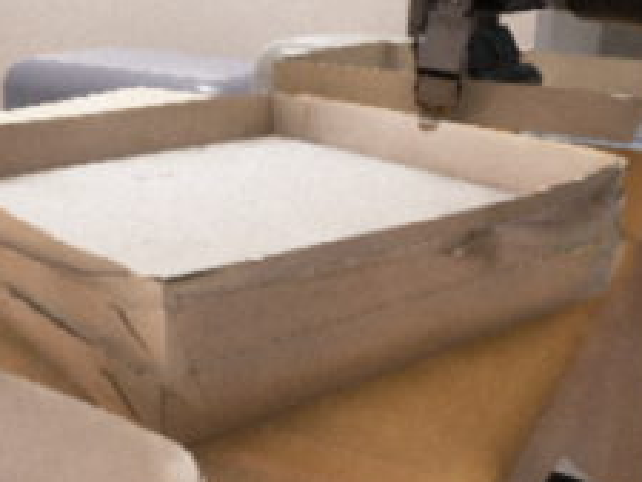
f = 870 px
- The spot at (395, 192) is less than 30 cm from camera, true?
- no
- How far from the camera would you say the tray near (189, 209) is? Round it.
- about 56 cm
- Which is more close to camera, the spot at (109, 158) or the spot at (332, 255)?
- the spot at (332, 255)
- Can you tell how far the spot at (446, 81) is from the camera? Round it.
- about 74 cm
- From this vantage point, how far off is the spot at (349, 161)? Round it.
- about 70 cm
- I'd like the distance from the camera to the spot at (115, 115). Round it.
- about 70 cm
